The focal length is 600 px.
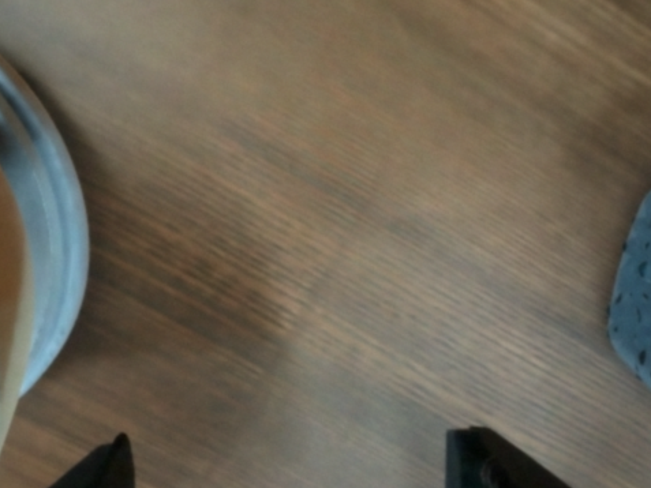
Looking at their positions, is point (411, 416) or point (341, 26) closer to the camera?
point (341, 26)

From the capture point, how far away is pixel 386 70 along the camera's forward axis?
7.92 inches

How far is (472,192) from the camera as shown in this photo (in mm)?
214

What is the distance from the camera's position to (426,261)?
8.60 inches

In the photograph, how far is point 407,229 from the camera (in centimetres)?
21.5

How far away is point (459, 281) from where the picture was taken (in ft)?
0.73

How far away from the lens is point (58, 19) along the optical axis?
0.615 ft

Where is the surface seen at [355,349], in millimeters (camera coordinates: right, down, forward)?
(11, 39, 224)

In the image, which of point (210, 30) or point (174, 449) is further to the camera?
point (174, 449)

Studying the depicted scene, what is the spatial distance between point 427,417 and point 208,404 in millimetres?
84

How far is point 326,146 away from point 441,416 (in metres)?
0.11

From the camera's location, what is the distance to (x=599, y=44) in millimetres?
206

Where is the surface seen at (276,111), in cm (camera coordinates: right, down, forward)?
(-1.7, -4.5, 20.1)

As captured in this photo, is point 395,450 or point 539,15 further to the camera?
point 395,450

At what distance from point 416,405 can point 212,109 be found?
13.4 cm

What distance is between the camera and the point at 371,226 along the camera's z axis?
8.41 inches

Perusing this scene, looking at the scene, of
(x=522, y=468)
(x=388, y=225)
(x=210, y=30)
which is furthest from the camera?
(x=388, y=225)

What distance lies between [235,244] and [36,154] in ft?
0.24

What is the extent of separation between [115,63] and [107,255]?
0.07 m

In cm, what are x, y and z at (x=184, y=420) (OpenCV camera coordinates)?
(-5.4, 6.7, 22.5)

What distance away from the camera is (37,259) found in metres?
0.17

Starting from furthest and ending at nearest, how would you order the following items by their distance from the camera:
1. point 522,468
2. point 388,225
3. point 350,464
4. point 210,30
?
point 350,464 > point 388,225 > point 210,30 > point 522,468

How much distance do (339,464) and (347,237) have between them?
9.1 cm
